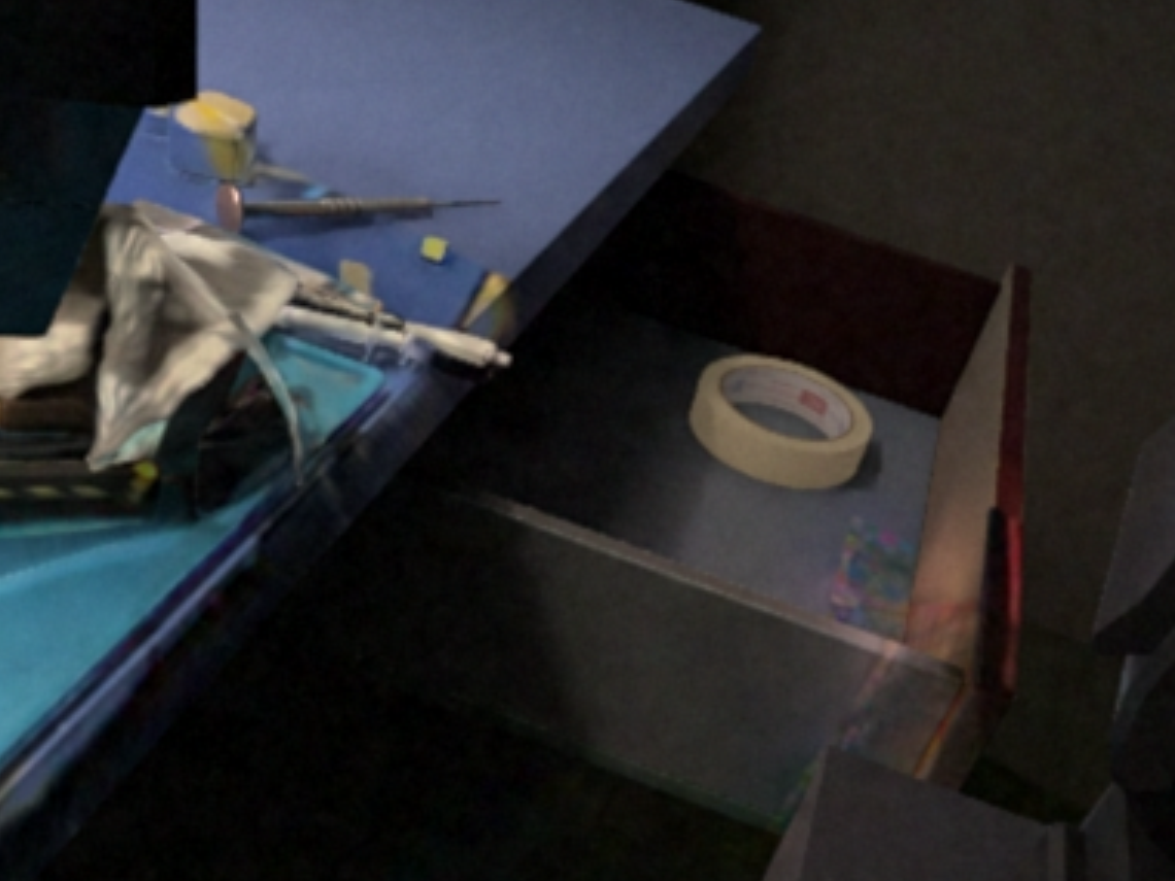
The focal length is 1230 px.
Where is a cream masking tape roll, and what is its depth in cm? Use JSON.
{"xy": [814, 471], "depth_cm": 68.7}
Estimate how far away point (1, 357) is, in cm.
30.3
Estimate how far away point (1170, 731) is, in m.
0.159
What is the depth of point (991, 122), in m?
1.388
